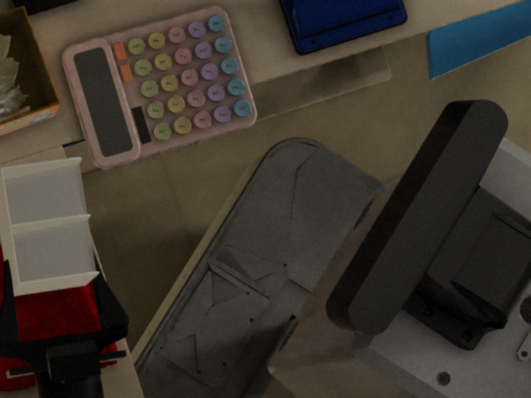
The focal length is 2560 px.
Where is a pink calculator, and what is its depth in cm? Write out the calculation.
Pixel: (169, 57)
Endpoints: (76, 110), (241, 62)
Apparent span = √((241 − 76)² + (110 − 62)²) = 172 px
True span ≈ 16.6 cm
Depth = focal length × true span ÷ apparent span = 2560 × 16.6 ÷ 172 = 247.1 cm
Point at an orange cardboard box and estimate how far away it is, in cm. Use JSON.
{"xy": [4, 24], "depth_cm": 244.3}
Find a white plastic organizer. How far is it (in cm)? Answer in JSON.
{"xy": [47, 206], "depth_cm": 222.8}
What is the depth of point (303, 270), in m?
2.98
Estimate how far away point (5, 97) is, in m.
2.37
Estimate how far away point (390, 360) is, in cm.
173.4
